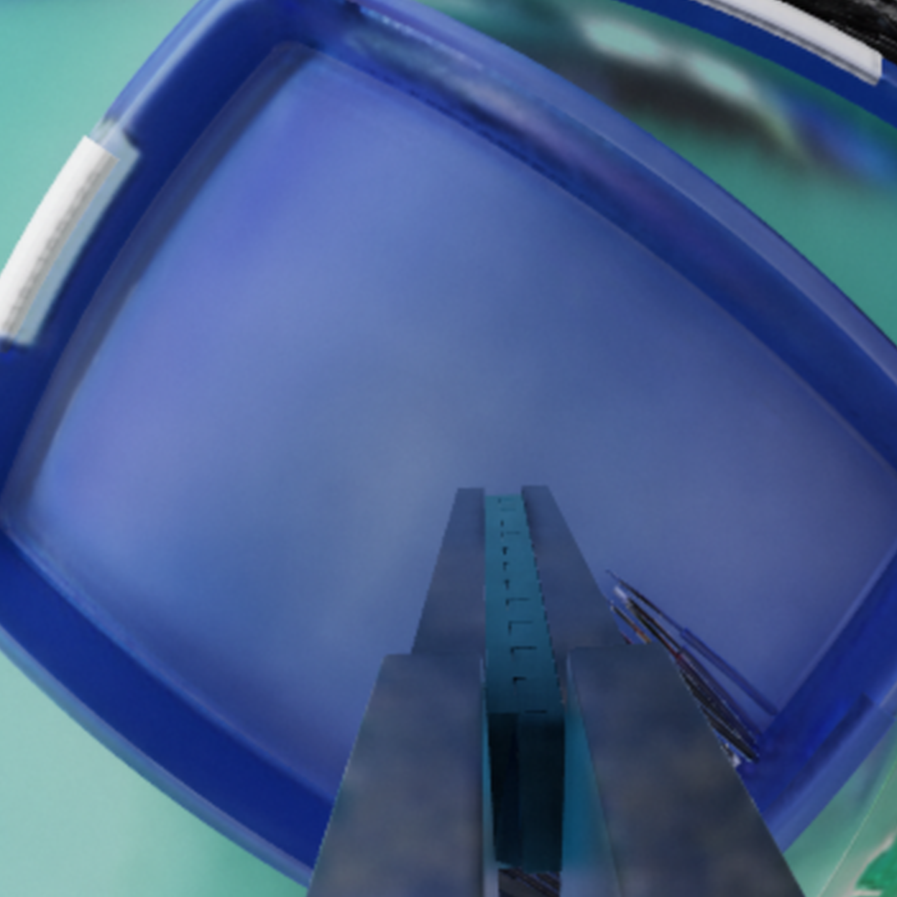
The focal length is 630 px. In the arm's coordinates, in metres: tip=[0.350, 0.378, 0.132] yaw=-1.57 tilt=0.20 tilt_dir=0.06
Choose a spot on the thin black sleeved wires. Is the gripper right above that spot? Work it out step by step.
Thin black sleeved wires: at (716, 701)
Spot straight below the gripper: (502, 506)
Gap right in the image ≈ 0.048 m
Gap up in the image ≈ -0.047 m
Image right, in the arm's axes = (cos(yaw), sin(yaw)) = (cos(-1.57), sin(-1.57)) = (0.001, -1.000)
Image up, in the arm's axes = (-sin(yaw), cos(yaw)) = (1.000, 0.001)
Move = gap right × image right + gap up × image up = 0.048 × (0.001, -1.000) + (-0.047) × (1.000, 0.001) = (-0.047, -0.048) m
Target = tip + move = (0.350, 0.378) + (-0.047, -0.048) = (0.303, 0.330) m
Distance to move = √((-0.047)² + (-0.048)²) = 0.067 m
Lined up (within 0.02 m)? 0.067 ≥ 0.02, so no
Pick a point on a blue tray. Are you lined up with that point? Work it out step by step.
Blue tray: at (218, 399)
Spot straight below the gripper: (502, 506)
Gap right in the image ≈ -0.061 m
Gap up in the image ≈ 0.027 m
Image right, in the arm's axes = (cos(yaw), sin(yaw)) = (cos(-1.57), sin(-1.57)) = (0.001, -1.000)
Image up, in the arm's axes = (-sin(yaw), cos(yaw)) = (1.000, 0.001)
Move = gap right × image right + gap up × image up = -0.061 × (0.001, -1.000) + 0.027 × (1.000, 0.001) = (0.027, 0.061) m
Target = tip + move = (0.350, 0.378) + (0.027, 0.061) = (0.377, 0.439) m
Distance to move = √(0.027² + 0.061²) = 0.067 m
Lined up (within 0.02 m)? 0.067 ≥ 0.02, so no
